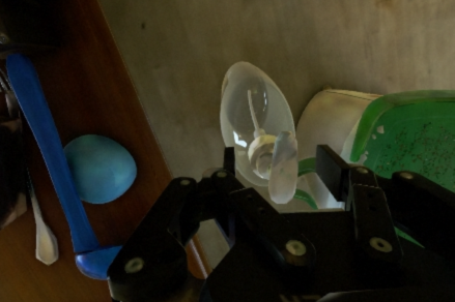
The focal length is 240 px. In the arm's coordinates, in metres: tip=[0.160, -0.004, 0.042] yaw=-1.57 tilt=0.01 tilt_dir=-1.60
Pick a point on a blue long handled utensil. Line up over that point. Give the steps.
Blue long handled utensil: at (43, 121)
Going straight down, the gripper lands at: (271, 150)
Error right in the image ≈ -0.181 m
Error up in the image ≈ 0.025 m
Image right, in the arm's axes = (cos(yaw), sin(yaw)) = (cos(-1.57), sin(-1.57)) = (0.001, -1.000)
Image up, in the arm's axes = (-sin(yaw), cos(yaw)) = (1.000, 0.001)
Move = error right * image right + error up * image up = -0.181 * (0.001, -1.000) + 0.025 * (1.000, 0.001) = (0.025, 0.181) m
New position = tip + move = (0.160, -0.004) + (0.025, 0.181) = (0.185, 0.177) m
Length of the move = sqrt(0.025^2 + 0.181^2) = 0.183 m
Already lined up (within 0.02 m)? 0.183 >= 0.02, so no
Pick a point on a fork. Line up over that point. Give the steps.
Fork: at (51, 246)
Going straight down, the gripper lands at: (271, 150)
Error right in the image ≈ -0.230 m
Error up in the image ≈ -0.126 m
Image right, in the arm's axes = (cos(yaw), sin(yaw)) = (cos(-1.57), sin(-1.57)) = (0.001, -1.000)
Image up, in the arm's axes = (-sin(yaw), cos(yaw)) = (1.000, 0.001)
Move = error right * image right + error up * image up = -0.230 * (0.001, -1.000) + (-0.126) * (1.000, 0.001) = (-0.126, 0.230) m
New position = tip + move = (0.160, -0.004) + (-0.126, 0.230) = (0.034, 0.226) m
Length of the move = sqrt((-0.126)^2 + 0.230^2) = 0.262 m
Already lined up (within 0.02 m)? 0.262 >= 0.02, so no
